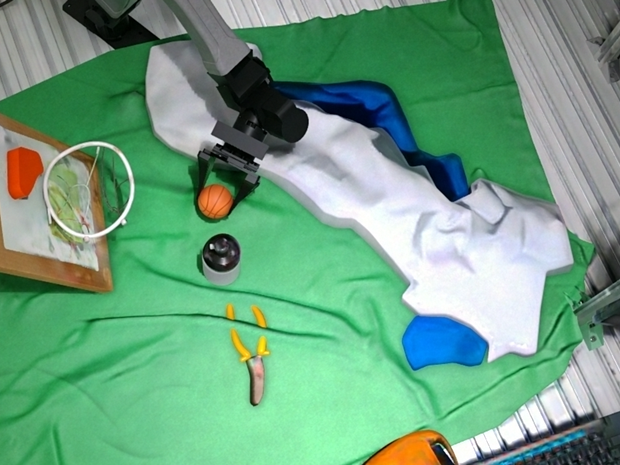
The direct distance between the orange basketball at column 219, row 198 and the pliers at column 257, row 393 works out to 0.33 m.
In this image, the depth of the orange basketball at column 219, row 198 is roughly 1.63 m.
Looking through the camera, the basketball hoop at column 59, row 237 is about 1.54 m away.
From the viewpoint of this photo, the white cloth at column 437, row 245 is 1.69 m away.
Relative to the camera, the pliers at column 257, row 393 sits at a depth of 1.63 m.
